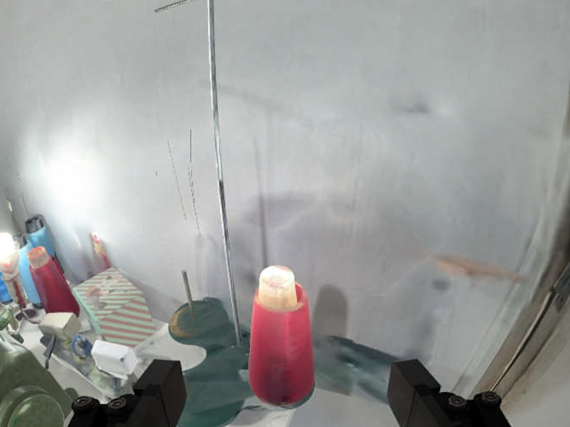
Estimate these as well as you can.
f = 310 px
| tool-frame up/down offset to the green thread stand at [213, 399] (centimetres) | down 17.8 |
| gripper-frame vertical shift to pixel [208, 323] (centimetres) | down 12.9 |
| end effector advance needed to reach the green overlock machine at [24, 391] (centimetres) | 14.5 |
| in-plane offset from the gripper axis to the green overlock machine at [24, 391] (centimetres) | left 31.7, then down 16.6 |
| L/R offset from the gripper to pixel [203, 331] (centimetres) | left 11.1 |
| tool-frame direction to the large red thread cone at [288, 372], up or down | down |
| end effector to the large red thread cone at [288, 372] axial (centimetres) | 18.3 |
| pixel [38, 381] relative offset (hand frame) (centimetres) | left 32.5, then down 17.4, then forward 18.4 |
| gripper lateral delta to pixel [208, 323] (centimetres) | left 10.6 |
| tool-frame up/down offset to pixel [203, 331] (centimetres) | down 13.6 |
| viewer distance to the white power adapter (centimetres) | 37.6 |
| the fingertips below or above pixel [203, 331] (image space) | below |
